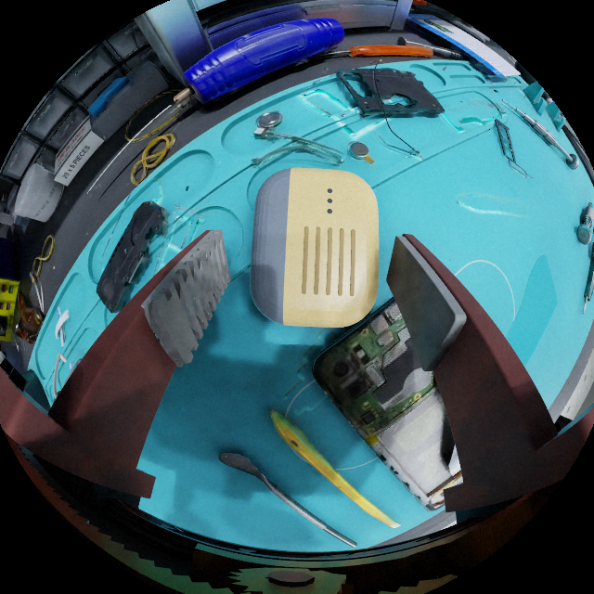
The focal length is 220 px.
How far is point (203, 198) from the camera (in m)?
0.097
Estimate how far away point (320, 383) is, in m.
0.089
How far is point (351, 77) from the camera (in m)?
0.094
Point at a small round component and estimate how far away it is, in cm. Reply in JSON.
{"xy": [274, 121], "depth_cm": 9.4}
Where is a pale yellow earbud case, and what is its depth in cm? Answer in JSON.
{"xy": [327, 225], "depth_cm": 7.2}
